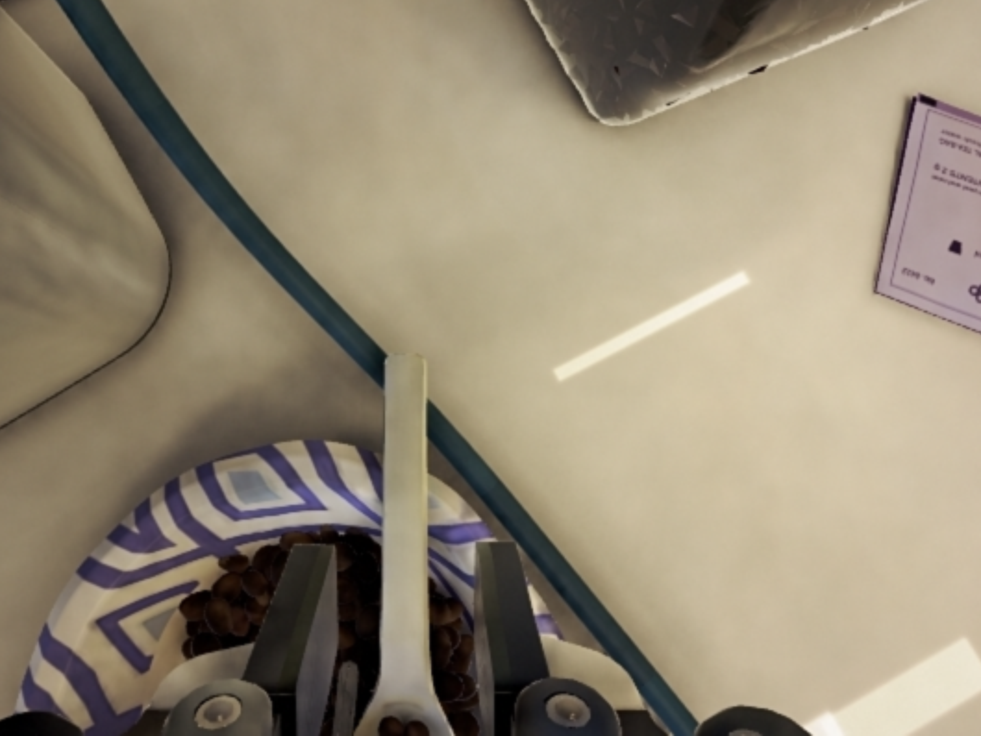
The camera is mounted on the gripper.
Is the utensil at (343, 709) sitting left or right of the fingertips?
left
Q: in the end effector's frame, how should the end effector translate to align with the blue cable at (100, 21)?
6.5 cm left and 10.6 cm up
Seen from my wrist camera, is the utensil at (343, 709) above or below my line, and how far?
7.4 cm down
My fingers vs the white plastic spoon at (406, 633): how far apart, left to right?
0.2 cm left
